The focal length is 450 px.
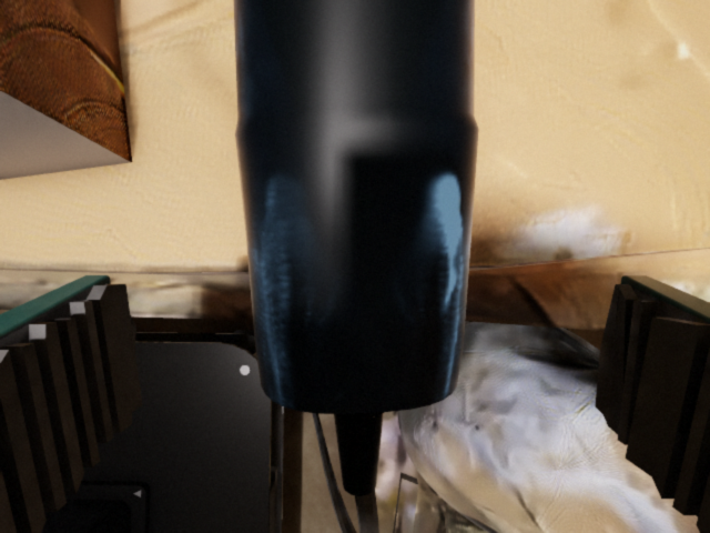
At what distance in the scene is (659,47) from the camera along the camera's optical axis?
0.550 feet

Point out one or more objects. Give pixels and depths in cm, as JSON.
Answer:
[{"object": "black power sander", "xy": [374, 250], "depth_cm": 9.8}, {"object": "rectangular block", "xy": [71, 42], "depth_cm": 13.5}, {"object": "dark cord", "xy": [343, 524], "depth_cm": 23.7}]

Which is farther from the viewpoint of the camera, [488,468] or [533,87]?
[488,468]

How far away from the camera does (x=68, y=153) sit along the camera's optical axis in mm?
148

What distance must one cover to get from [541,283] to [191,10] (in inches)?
7.02

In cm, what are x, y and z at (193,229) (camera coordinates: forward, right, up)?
(16.5, -5.9, 1.4)

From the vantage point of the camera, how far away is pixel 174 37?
168 mm

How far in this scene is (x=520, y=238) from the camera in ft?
0.540

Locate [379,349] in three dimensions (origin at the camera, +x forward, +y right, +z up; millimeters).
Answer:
(105, 6, -19)

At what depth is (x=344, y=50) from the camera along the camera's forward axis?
9.1 cm

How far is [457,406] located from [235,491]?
0.996ft

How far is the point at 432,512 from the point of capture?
3.049 ft

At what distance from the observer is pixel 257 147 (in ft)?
0.322

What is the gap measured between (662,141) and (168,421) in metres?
0.573

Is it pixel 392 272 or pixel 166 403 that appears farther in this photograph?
pixel 166 403

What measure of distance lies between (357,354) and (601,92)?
138mm

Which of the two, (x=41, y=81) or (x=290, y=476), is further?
(x=290, y=476)

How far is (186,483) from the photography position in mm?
556
